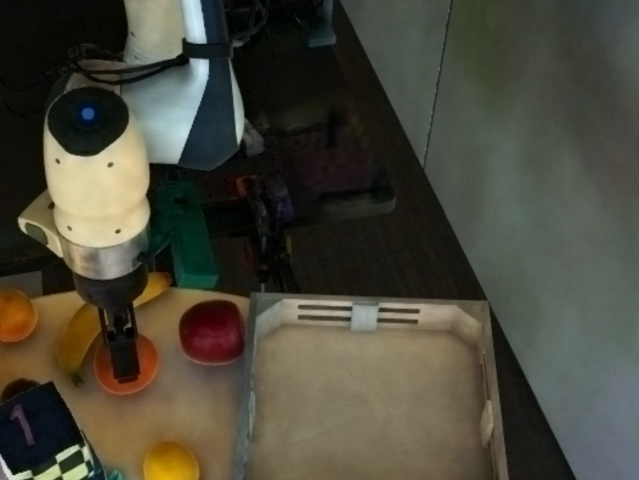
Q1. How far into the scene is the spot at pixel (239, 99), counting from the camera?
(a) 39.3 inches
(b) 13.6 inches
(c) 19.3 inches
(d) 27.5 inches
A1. (a)

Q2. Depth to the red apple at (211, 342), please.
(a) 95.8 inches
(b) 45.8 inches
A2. (b)

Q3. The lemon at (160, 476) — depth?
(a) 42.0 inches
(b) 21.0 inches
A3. (a)

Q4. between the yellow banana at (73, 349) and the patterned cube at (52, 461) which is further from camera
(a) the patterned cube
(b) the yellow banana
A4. (b)

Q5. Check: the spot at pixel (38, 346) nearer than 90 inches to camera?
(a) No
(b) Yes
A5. (b)

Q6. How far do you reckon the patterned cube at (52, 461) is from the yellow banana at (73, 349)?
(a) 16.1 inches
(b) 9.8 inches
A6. (b)

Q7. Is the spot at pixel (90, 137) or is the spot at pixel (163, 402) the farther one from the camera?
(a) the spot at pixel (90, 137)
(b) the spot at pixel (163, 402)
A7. (b)

